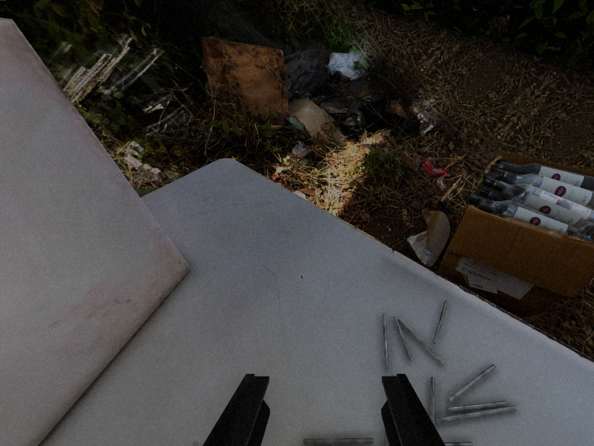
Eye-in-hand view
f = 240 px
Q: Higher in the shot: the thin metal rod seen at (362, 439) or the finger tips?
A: The finger tips.
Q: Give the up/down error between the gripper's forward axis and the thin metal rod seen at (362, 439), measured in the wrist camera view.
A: 52 mm down.
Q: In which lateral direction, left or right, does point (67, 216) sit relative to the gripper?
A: Left.
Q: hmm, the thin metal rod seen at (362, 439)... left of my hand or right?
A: Right.
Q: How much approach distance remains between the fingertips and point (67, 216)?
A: 19 mm.
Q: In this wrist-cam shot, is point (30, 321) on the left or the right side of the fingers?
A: Left.
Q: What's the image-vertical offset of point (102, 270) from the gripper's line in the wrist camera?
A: 52 mm up.
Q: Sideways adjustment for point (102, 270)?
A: 151 mm left.
